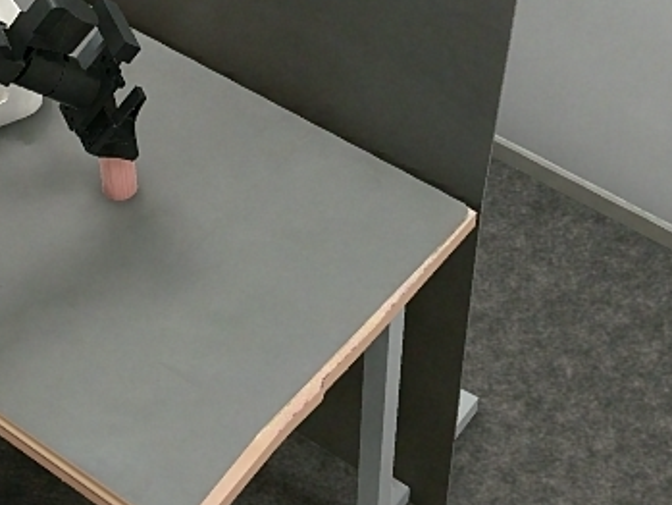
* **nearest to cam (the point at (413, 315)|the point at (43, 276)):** the point at (43, 276)
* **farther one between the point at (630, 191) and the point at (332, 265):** the point at (630, 191)
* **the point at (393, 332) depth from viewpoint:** 228 centimetres
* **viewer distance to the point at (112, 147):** 201 centimetres
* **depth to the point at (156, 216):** 211 centimetres
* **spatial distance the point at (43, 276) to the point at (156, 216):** 17 centimetres
